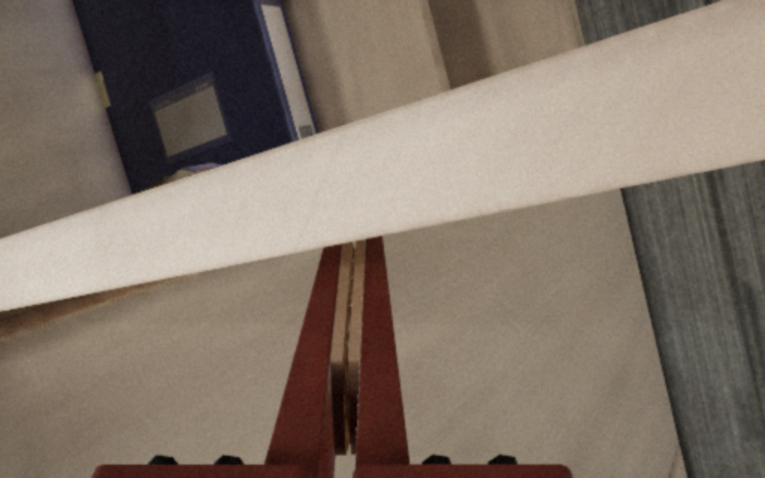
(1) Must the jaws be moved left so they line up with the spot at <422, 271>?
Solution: no
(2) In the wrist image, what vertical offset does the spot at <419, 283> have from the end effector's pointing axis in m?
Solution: 0.142 m down
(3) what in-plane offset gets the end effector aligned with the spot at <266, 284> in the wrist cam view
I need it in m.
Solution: 0.046 m left, then 0.083 m down
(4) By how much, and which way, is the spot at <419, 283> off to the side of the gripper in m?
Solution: 0.029 m right
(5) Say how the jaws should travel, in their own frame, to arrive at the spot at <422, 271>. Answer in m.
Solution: 0.031 m right, then 0.139 m down, then 0.216 m forward
